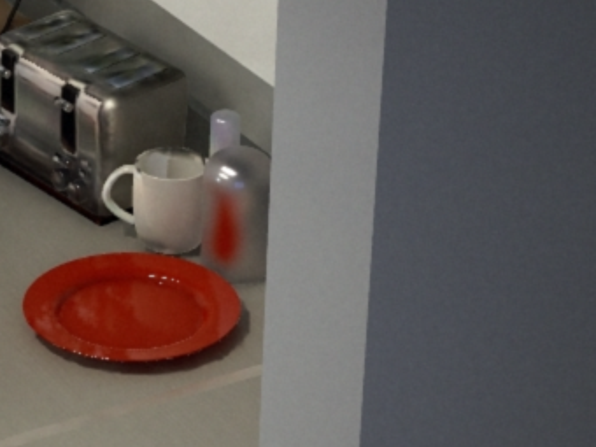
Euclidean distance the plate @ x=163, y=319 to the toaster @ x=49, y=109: 0.4 meters
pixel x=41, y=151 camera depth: 3.6 meters
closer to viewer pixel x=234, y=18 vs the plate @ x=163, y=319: pixel x=234, y=18
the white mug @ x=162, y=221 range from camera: 3.5 meters
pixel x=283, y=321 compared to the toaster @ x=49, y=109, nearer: pixel x=283, y=321
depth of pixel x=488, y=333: 1.8 meters
